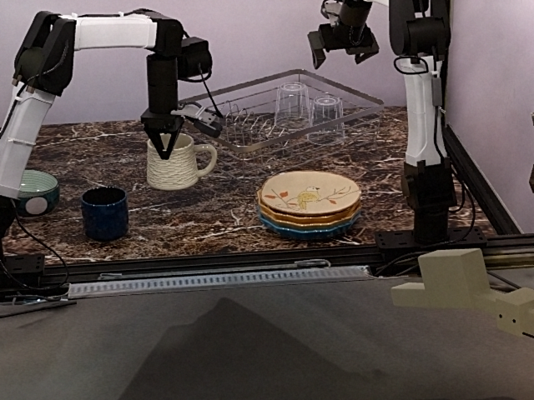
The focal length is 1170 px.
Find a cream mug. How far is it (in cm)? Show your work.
Pixel: (180, 174)
Edge pixels: (147, 162), (216, 162)
Span in the image = 216 - 147 = 69 px
True span ≈ 13.4 cm
Distance = focal length × true span / span in the image = 1170 × 13.4 / 69 = 227.2 cm
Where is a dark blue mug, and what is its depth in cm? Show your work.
Pixel: (98, 219)
Edge pixels: (81, 216), (128, 211)
Span in the image = √((128 - 81)² + (216 - 211)²) = 47 px
True span ≈ 8.7 cm
Distance = focal length × true span / span in the image = 1170 × 8.7 / 47 = 216.6 cm
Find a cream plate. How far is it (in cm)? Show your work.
Pixel: (290, 194)
Edge pixels: (260, 193), (361, 193)
Span in the image = 361 - 260 = 101 px
True span ≈ 19.3 cm
Distance = focal length × true span / span in the image = 1170 × 19.3 / 101 = 223.6 cm
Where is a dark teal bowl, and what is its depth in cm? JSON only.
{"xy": [42, 209], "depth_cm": 226.5}
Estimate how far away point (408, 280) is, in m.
2.042
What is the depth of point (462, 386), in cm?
174.9
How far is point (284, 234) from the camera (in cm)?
219.2
